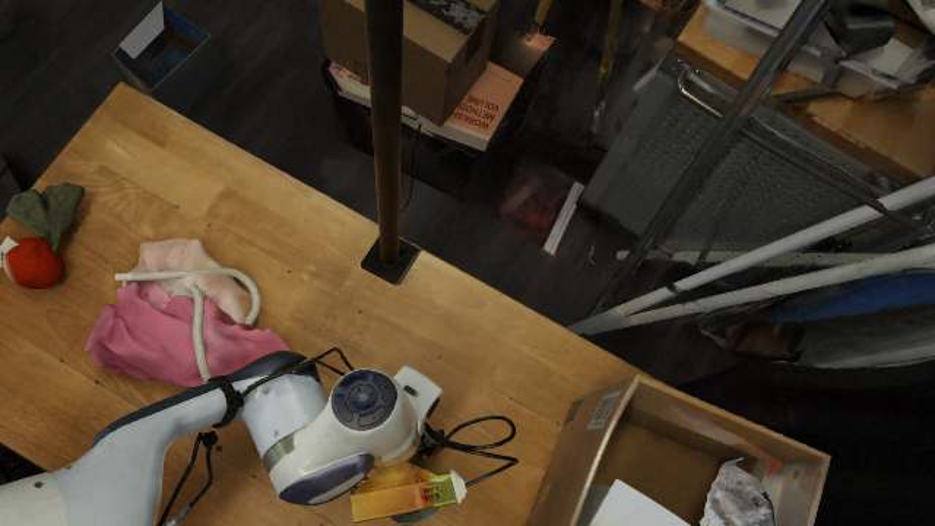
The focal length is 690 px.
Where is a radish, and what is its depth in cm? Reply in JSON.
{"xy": [34, 265], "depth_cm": 104.9}
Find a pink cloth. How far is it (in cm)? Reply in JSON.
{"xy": [162, 342], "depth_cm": 101.5}
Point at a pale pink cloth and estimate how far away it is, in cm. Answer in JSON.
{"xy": [181, 254], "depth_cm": 109.4}
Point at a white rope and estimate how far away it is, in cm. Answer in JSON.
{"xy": [154, 275], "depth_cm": 106.3}
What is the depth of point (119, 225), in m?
1.16
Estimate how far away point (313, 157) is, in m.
2.18
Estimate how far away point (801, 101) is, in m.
1.25
